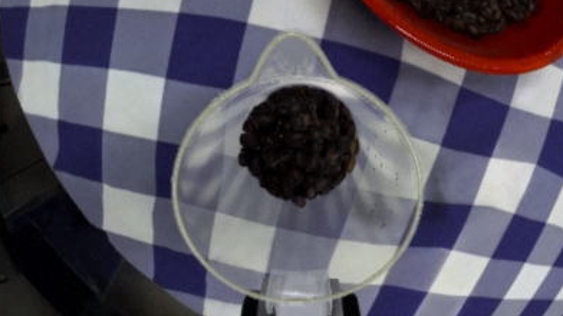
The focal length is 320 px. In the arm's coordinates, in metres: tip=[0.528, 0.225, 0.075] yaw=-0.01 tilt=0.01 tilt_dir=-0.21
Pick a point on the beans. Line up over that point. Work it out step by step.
Beans: at (305, 151)
Spot straight below the gripper: (301, 220)
Error right in the image ≈ 0.002 m
Error up in the image ≈ 0.057 m
Image right, in the arm's axes = (cos(yaw), sin(yaw)) = (cos(-0.01), sin(-0.01)) = (1.000, -0.010)
Image up, in the arm's axes = (-sin(yaw), cos(yaw)) = (0.010, 1.000)
Move = error right × image right + error up × image up = 0.002 × (1.000, -0.010) + 0.057 × (0.010, 1.000) = (0.003, 0.057) m
New position = tip + move = (0.528, 0.225) + (0.003, 0.057) = (0.531, 0.282) m
Distance to move = √(0.003² + 0.057²) = 0.057 m
Already lined up (within 0.02 m)? 0.057 ≥ 0.02, so no
